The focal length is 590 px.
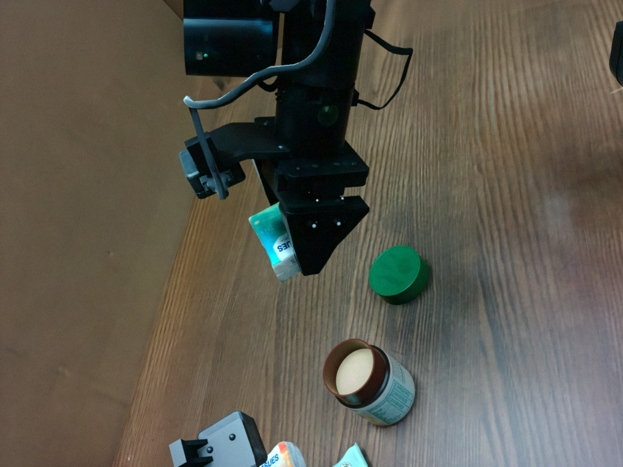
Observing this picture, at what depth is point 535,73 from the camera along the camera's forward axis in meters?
0.76

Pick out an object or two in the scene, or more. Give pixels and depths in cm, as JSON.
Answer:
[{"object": "open cylindrical container", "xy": [355, 387], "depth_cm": 58.4}]

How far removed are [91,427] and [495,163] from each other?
63.7 centimetres

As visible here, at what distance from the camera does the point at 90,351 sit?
83.9cm

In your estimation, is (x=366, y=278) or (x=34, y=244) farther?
(x=34, y=244)

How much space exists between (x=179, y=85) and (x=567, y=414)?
881 mm

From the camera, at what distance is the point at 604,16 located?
0.74 metres

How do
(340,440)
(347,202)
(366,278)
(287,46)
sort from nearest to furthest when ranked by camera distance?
(287,46) → (347,202) → (340,440) → (366,278)

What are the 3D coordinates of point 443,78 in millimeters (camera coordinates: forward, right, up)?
(855, 190, 223)

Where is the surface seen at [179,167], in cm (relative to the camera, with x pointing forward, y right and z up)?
(107.2, -23.8, 12.0)

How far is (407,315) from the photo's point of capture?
2.199 feet

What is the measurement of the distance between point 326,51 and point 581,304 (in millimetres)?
348

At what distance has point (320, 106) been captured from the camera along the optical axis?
0.43 m

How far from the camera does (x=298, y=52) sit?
1.347 ft

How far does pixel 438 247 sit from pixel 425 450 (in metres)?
0.23

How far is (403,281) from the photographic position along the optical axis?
26.41 inches

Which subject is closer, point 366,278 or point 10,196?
point 366,278

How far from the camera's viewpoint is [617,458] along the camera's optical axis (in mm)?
477
